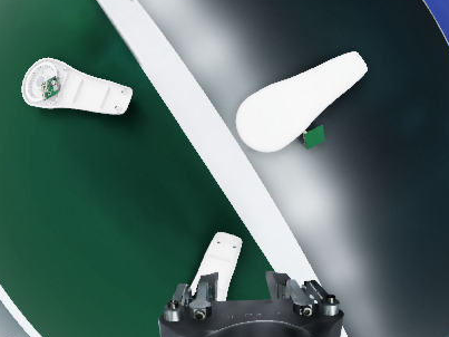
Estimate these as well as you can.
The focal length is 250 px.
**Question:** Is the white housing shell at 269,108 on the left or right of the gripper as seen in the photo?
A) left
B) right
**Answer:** B

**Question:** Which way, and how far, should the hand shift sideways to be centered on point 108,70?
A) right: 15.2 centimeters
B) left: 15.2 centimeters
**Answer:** B

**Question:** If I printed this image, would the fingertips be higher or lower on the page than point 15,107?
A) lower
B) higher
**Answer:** A

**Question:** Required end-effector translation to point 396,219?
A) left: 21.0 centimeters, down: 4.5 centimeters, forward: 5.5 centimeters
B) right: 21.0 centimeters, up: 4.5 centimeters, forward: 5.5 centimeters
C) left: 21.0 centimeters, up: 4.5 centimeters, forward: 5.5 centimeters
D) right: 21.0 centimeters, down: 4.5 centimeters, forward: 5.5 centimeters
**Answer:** B

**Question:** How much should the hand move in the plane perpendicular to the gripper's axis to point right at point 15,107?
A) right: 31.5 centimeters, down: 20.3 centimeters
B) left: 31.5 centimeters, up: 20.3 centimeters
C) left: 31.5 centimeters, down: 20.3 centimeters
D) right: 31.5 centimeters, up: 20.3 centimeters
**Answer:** B

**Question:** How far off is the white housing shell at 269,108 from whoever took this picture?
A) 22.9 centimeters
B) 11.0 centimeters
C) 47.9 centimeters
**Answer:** A

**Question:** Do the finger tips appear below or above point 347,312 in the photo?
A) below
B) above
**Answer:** B

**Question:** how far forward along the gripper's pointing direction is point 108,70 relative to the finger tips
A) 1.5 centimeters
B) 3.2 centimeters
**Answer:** A

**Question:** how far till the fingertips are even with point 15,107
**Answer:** 2.0 centimeters

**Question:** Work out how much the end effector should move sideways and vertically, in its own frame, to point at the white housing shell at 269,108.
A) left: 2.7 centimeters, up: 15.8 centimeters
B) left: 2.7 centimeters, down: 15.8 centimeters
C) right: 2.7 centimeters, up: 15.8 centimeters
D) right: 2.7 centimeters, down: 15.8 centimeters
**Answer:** C

